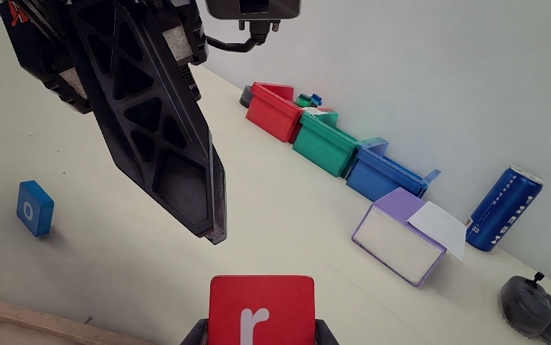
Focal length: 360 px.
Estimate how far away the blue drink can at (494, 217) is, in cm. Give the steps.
True size ≈ 14.9 cm
Endpoints: (472, 246), (529, 172)
Apparent size = sqrt((529 - 472)^2 + (246 - 172)^2) = 93 px
Depth = focal length * true size / apparent size = 360 * 14.9 / 93 = 57.7 cm
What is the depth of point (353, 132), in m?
0.781
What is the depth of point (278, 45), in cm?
84.5
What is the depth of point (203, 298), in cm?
28.8
